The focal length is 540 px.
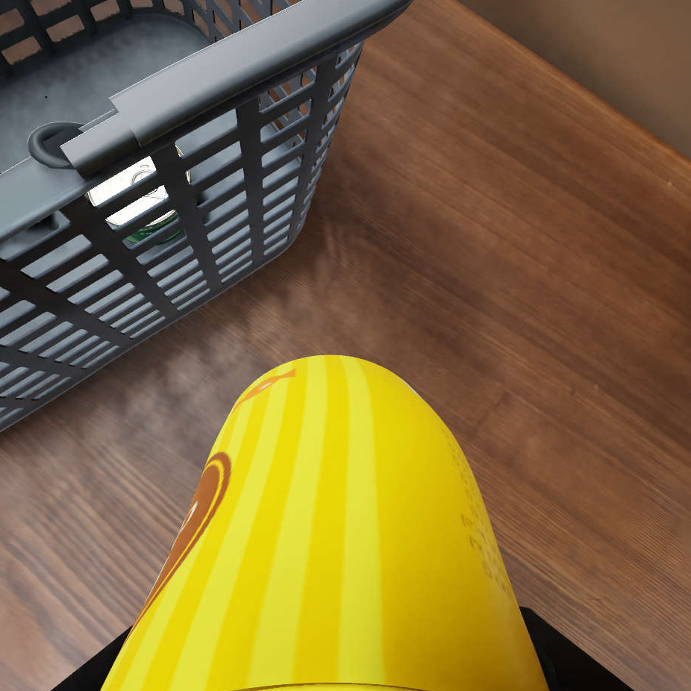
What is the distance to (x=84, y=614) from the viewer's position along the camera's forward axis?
1.221ft

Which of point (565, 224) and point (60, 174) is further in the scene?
point (565, 224)

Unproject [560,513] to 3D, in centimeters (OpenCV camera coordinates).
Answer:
(16.8, 13.1, 41.9)

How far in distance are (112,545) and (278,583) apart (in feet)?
1.264

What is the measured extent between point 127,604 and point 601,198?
50.5cm

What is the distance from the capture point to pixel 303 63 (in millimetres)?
167

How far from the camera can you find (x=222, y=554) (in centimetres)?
6.2

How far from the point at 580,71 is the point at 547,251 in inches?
7.02

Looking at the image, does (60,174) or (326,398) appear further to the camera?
(60,174)

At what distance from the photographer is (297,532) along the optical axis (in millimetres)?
61

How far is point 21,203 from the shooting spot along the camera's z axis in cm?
14.9

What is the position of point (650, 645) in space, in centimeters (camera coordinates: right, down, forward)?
(23.0, 22.7, 40.5)

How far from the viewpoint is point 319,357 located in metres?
0.109

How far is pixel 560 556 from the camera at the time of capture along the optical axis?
412 mm

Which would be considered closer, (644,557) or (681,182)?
(644,557)

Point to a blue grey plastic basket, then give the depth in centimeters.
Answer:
(59, 257), 39.7 centimeters

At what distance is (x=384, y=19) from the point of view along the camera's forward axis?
175 mm

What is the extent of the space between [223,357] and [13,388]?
0.484 feet
